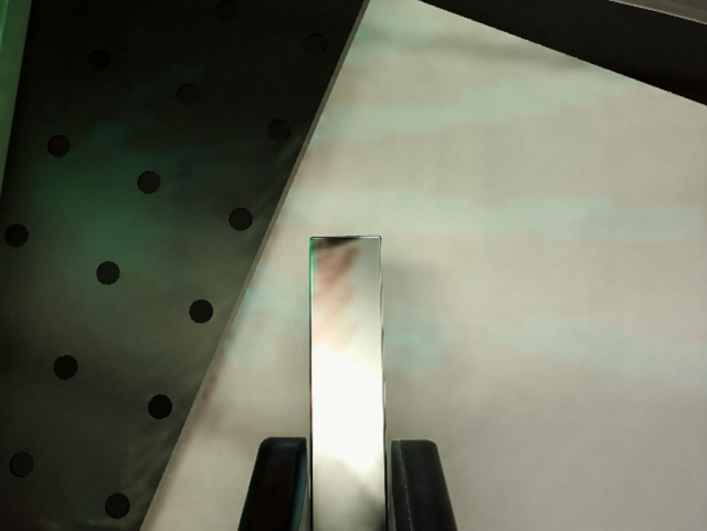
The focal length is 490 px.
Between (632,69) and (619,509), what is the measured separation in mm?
120

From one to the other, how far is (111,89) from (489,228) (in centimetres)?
10.7

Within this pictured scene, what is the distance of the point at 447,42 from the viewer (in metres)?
0.14

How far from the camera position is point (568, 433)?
12.6 cm

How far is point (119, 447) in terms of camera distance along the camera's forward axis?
121mm

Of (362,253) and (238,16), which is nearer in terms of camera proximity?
(362,253)

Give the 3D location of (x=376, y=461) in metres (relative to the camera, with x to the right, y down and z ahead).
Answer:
(0.004, 0.032, 0.081)

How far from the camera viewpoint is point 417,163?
0.13 metres

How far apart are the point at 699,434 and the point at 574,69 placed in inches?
3.98

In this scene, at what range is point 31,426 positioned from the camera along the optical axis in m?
0.12

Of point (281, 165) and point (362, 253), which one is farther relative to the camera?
point (281, 165)

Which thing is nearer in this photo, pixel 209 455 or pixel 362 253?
pixel 362 253

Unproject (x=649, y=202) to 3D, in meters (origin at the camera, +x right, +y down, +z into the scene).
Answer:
(0.079, -0.017, 0.132)

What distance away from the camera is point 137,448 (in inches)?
4.77

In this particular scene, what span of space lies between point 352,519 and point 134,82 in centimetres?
11.8

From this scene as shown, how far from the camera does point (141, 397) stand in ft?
0.40

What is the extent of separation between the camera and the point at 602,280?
0.427ft
